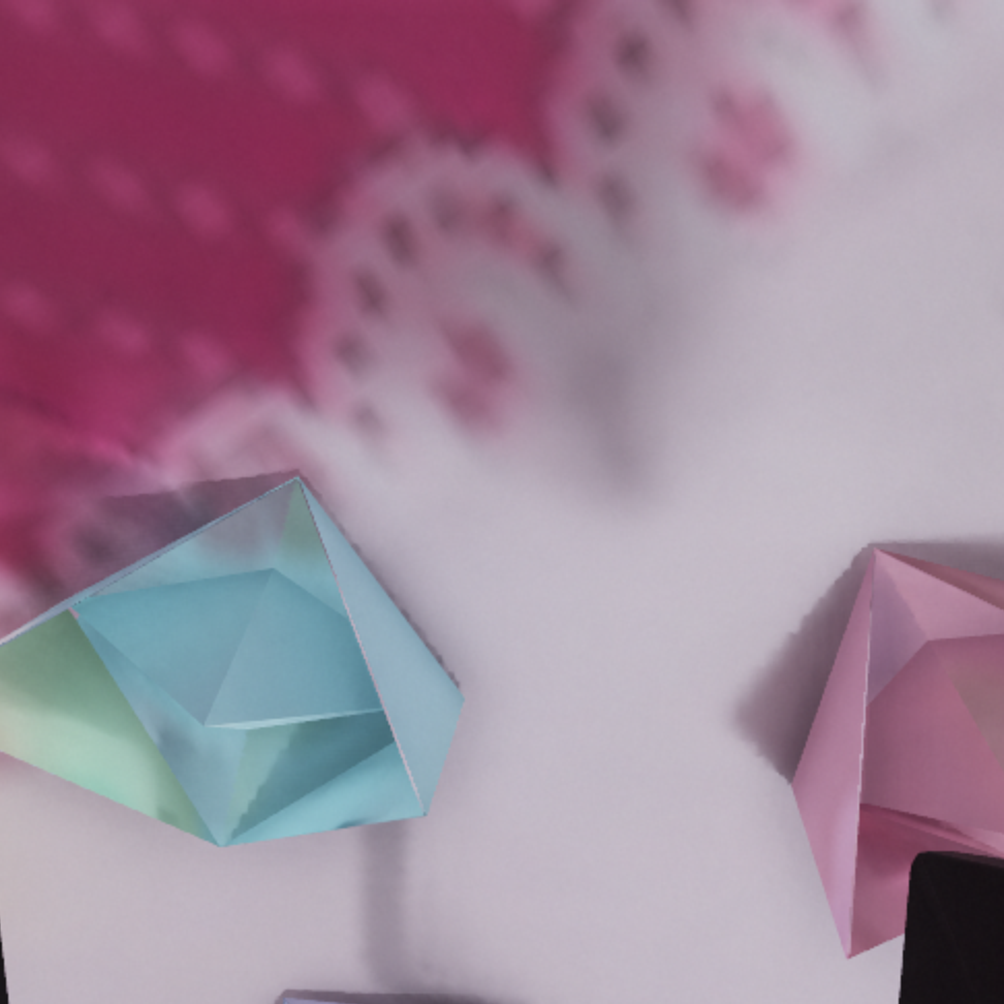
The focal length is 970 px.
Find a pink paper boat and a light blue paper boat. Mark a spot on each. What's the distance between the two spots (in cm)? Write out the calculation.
Pink paper boat: pixel (957, 678), depth ≈ 11.7 cm
Light blue paper boat: pixel (182, 701), depth ≈ 10.3 cm
Difference in the image plane ≈ 8.9 cm
Depth difference = 11.7 - 10.3 = 1.4 cm
Straight-line distance = √(difference in the image plane² + depth difference²) = √(8.9² + 1.4²) = 9.0 cm
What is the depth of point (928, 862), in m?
0.063
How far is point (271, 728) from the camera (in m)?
0.125
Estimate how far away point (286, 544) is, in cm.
11.7
